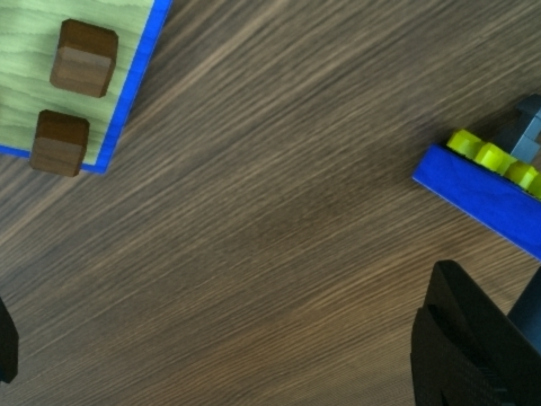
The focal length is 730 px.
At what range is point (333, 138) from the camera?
233mm

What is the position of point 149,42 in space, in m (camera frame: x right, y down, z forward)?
(-0.029, -0.039, 0.177)

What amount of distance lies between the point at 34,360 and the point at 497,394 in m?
0.306

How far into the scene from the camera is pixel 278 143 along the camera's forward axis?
23.4 centimetres

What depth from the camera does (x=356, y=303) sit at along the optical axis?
1.050 feet

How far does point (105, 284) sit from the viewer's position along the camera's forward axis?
29.7 centimetres

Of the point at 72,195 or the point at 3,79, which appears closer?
the point at 3,79

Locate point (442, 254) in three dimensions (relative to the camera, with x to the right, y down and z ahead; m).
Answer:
(0.068, 0.020, 0.291)

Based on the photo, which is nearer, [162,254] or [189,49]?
[189,49]

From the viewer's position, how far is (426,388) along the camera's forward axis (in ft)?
0.356

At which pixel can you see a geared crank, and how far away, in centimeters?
(506,174), 21.2 centimeters

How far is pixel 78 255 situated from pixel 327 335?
0.126 m

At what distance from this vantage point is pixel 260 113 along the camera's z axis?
0.222 meters

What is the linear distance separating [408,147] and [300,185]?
1.52 inches

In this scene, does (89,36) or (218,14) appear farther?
(218,14)

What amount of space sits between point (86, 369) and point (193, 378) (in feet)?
0.177

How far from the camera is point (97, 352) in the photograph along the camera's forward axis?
34.5cm

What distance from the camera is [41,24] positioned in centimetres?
17.1
